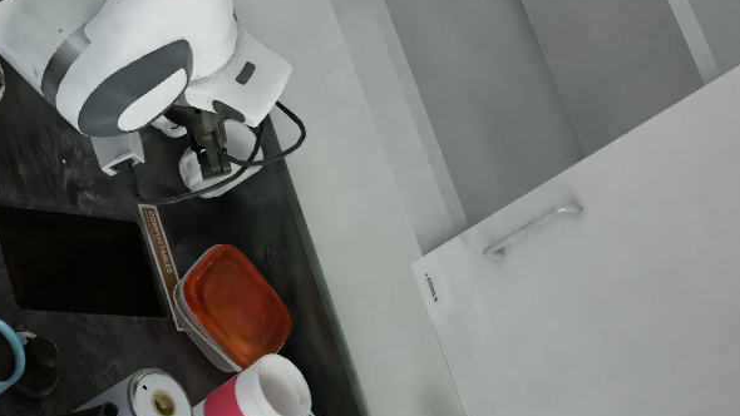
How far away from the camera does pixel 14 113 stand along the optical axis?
7.048ft

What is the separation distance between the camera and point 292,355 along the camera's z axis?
2286 millimetres

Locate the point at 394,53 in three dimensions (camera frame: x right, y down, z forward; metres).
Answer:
(0.026, -0.162, 1.844)

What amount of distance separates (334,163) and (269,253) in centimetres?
15.0

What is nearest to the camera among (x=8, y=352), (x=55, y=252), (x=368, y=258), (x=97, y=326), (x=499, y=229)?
(x=499, y=229)

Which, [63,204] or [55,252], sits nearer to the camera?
[63,204]

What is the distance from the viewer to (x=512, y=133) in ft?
6.343

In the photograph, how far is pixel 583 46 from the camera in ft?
6.751

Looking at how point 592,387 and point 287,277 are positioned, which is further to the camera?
point 287,277

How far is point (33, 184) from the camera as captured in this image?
2111 millimetres

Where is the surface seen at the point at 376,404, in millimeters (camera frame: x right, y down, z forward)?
(9, 249, 2220)

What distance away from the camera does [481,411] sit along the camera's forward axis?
5.614 feet

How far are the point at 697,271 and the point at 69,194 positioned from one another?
0.880 metres

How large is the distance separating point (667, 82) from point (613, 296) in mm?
433

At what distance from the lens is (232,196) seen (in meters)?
2.378

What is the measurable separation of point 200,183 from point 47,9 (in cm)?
92.8

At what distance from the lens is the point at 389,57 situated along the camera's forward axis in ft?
6.083

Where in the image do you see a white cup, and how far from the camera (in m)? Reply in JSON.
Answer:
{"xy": [266, 412], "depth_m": 1.986}
